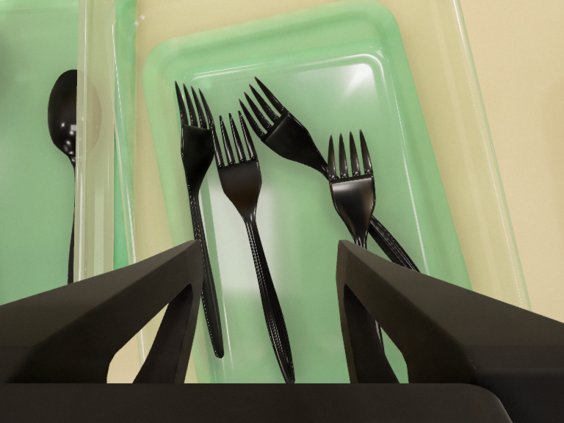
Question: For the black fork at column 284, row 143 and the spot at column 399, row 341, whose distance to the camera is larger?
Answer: The black fork at column 284, row 143

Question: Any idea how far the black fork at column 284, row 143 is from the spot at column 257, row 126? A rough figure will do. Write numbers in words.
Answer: Two centimetres

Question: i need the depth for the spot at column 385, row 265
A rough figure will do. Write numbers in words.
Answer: Eight centimetres

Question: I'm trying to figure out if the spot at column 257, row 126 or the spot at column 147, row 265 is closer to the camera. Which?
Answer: The spot at column 147, row 265

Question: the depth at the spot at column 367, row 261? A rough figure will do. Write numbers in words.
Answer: Nine centimetres

